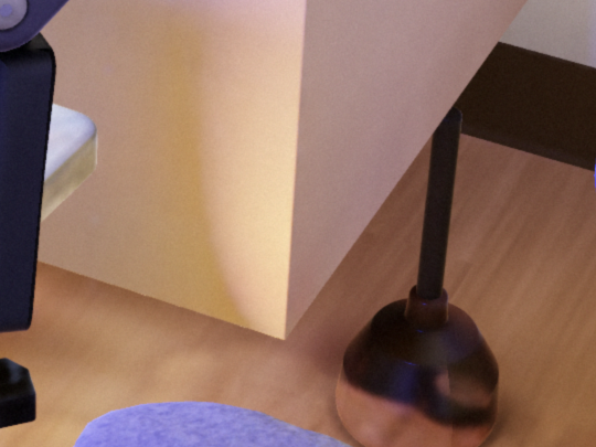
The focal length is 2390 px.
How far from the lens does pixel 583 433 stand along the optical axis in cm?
203.4

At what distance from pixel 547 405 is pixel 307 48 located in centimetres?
68.7

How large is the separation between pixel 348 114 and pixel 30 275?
130.3 centimetres

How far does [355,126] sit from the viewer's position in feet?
5.27

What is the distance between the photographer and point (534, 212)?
2286mm

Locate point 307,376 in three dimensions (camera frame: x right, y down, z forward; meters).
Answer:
(0.008, 0.133, 2.075)

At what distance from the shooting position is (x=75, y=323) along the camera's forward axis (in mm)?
2116

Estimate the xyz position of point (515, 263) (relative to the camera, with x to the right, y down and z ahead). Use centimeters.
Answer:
(20.3, 3.7, 222.0)

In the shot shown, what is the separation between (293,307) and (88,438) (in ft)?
2.26

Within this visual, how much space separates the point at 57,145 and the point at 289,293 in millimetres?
536

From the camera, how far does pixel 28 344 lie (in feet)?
6.86

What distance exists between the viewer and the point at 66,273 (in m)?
2.17

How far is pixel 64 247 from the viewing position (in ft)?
5.35

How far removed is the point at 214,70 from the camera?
1493mm

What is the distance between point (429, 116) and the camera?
5.826 ft

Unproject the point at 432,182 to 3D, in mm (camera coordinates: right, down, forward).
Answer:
(106, -32, 1892)

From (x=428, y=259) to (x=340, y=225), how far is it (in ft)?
1.01
